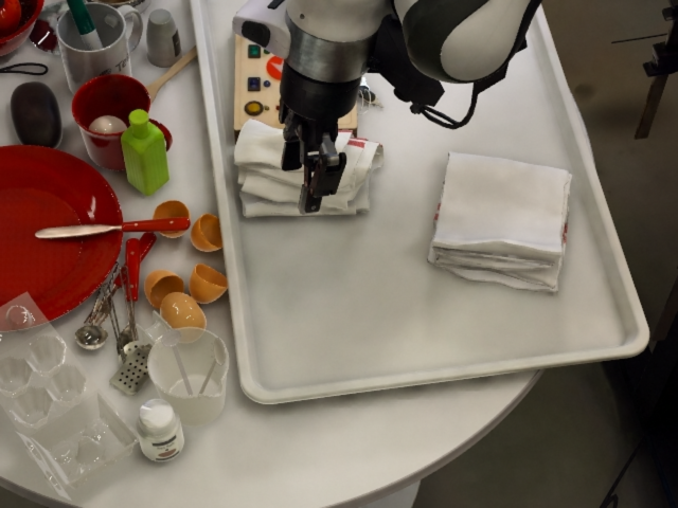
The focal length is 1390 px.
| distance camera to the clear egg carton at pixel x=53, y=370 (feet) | 4.9 |
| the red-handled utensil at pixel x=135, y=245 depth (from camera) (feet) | 5.2 |
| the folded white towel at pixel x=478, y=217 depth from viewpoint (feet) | 5.3 |
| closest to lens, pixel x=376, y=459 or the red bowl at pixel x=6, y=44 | pixel x=376, y=459 |
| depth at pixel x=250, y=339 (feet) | 5.0 |
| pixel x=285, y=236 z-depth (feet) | 5.3 |
